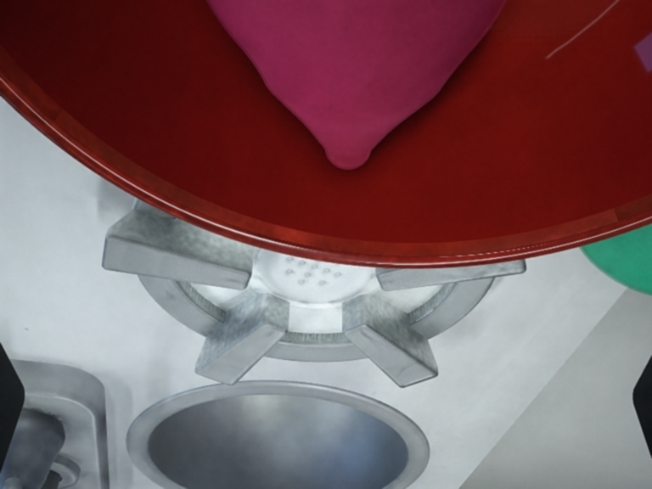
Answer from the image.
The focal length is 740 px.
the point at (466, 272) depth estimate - 242mm
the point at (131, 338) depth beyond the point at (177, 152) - 174mm
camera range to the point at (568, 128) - 155mm
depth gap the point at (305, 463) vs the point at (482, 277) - 229mm
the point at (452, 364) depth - 332mm
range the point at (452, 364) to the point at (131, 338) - 142mm
